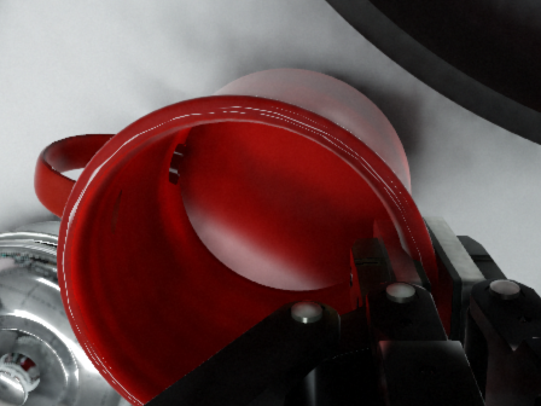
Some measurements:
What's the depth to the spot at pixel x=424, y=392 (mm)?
89
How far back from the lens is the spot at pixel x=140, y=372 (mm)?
173
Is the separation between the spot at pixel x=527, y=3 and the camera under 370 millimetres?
Yep.
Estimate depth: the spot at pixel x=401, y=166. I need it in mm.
188
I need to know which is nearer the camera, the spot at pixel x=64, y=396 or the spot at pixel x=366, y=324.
spot at pixel x=366, y=324
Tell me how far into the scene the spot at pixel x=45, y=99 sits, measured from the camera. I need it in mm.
240
